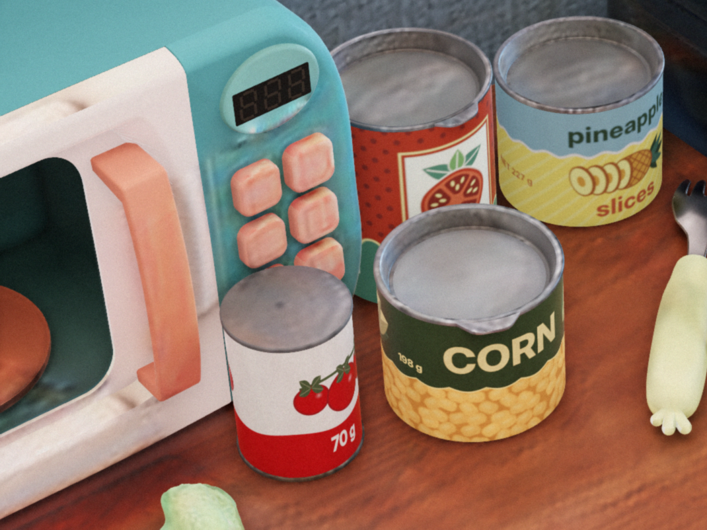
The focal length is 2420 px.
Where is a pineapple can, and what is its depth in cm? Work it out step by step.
Pixel: (583, 117)
Edge pixels: (578, 15), (578, 226)
Size in the image = 226 - 15 = 211 px
True size: about 8.6 cm
Depth = focal length * true size / size in the image = 2420 * 8.6 / 211 = 98.6 cm
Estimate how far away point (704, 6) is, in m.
0.986
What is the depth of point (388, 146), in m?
0.866
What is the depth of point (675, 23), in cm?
98.0
